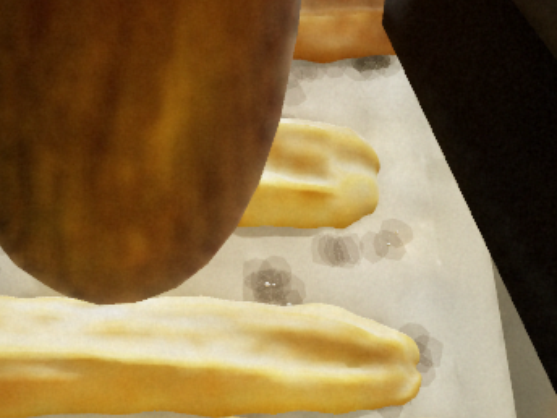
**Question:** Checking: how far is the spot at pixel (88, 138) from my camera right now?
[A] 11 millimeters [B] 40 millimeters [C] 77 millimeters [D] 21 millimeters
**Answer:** [C]

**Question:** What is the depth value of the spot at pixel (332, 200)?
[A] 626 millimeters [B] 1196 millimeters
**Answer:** [A]

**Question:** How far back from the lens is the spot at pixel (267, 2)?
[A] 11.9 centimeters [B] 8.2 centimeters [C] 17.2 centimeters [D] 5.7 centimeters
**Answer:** [B]

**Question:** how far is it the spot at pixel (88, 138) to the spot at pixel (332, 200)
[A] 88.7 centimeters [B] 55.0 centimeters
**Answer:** [B]

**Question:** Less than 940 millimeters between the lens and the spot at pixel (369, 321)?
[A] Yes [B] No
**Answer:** [A]

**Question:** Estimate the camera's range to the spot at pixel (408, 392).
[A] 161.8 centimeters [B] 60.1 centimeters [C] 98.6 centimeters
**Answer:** [B]

